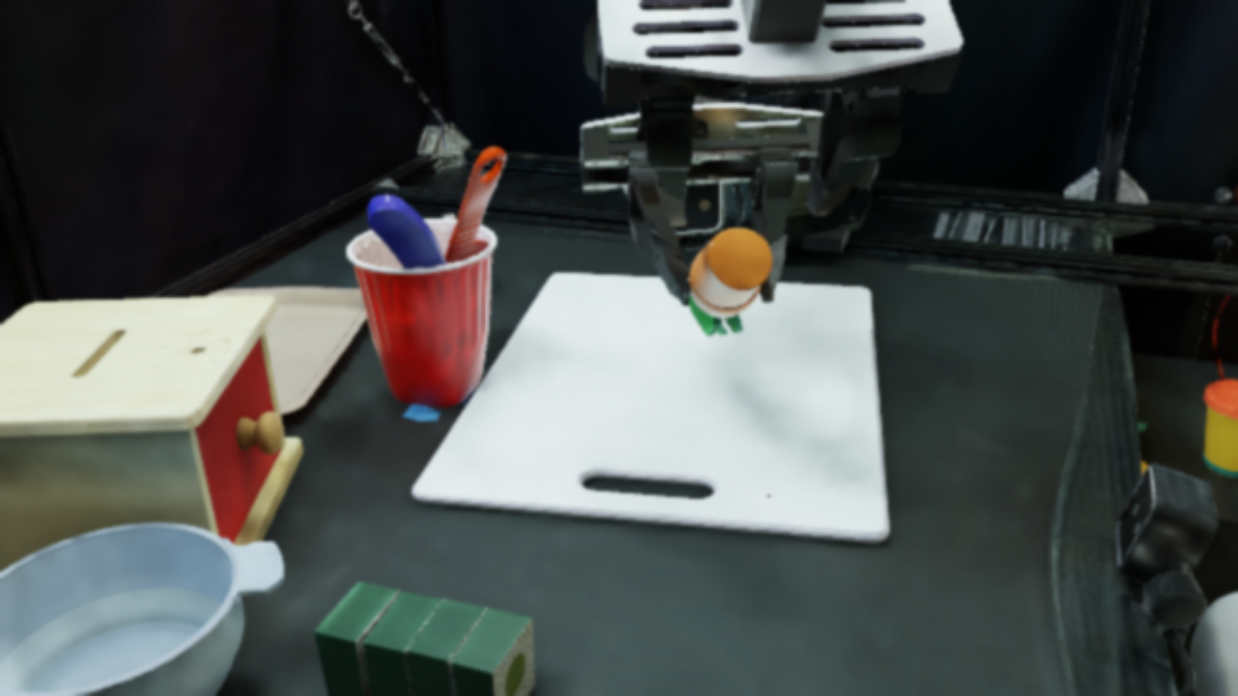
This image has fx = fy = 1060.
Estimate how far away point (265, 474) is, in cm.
63.1
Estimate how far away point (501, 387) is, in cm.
74.5
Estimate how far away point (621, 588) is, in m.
0.55
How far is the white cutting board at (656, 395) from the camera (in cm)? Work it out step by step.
Real size ≈ 27.5 cm
Opposite edges: (483, 380), (879, 416)
Size in the image = sqrt((879 - 483)^2 + (416 - 380)^2) = 398 px
Depth = focal length * real size / size in the image = 1060 * 27.5 / 398 = 73.2 cm
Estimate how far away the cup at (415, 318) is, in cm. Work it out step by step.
Real size ≈ 8.1 cm
Opposite edges: (367, 320), (489, 316)
Size in the image = sqrt((489 - 367)^2 + (320 - 316)^2) = 122 px
Depth = focal length * real size / size in the image = 1060 * 8.1 / 122 = 70.4 cm
